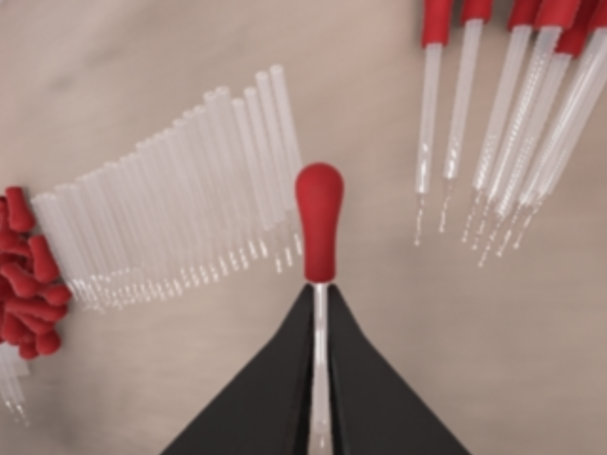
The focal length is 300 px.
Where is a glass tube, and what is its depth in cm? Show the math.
Position in the image: (178, 204)
Endpoints: (157, 134), (206, 282)
Span in the image = √((206 - 157)² + (282 - 134)²) = 156 px
Actual span ≈ 9.4 cm
Depth = focal length · actual span / span in the image = 300 · 9.4 / 156 = 18.1 cm
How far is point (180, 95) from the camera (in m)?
0.182
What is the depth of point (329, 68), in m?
0.148
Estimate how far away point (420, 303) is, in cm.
14.4
